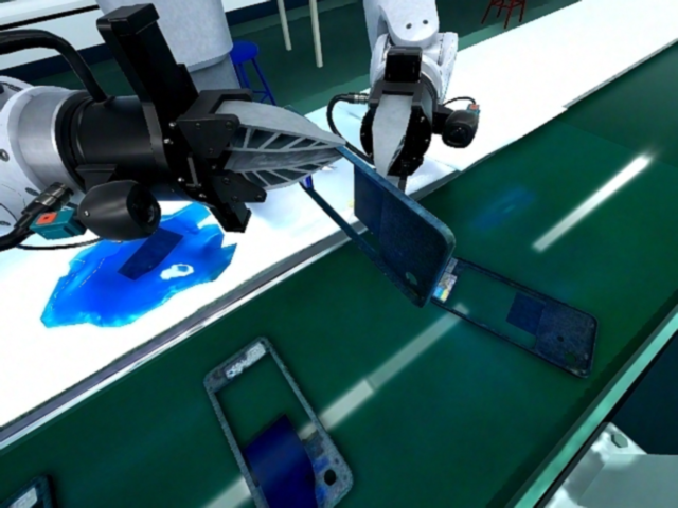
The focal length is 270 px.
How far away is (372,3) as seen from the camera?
34.2 cm

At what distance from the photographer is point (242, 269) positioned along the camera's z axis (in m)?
0.34

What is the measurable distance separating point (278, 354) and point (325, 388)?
0.214 feet

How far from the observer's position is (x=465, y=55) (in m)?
0.68

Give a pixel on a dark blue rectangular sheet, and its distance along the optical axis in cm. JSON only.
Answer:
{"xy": [277, 453], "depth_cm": 24.3}

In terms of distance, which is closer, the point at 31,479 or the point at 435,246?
the point at 435,246

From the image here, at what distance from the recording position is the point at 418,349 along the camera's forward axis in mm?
294

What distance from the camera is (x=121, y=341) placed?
299 millimetres

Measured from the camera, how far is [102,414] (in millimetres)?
278

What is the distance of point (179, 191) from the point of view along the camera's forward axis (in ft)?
0.54

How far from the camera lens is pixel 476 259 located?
0.35 metres

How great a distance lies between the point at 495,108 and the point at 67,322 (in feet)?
2.46

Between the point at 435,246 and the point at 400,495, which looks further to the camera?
the point at 400,495

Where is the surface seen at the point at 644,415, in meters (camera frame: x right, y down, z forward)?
(0.265, 0.140, 0.234)

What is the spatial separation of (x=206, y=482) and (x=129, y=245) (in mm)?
292

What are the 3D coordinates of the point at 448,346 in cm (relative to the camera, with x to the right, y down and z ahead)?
(11.9, 10.1, 29.4)

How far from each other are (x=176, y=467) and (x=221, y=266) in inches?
8.10

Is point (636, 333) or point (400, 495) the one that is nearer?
point (400, 495)
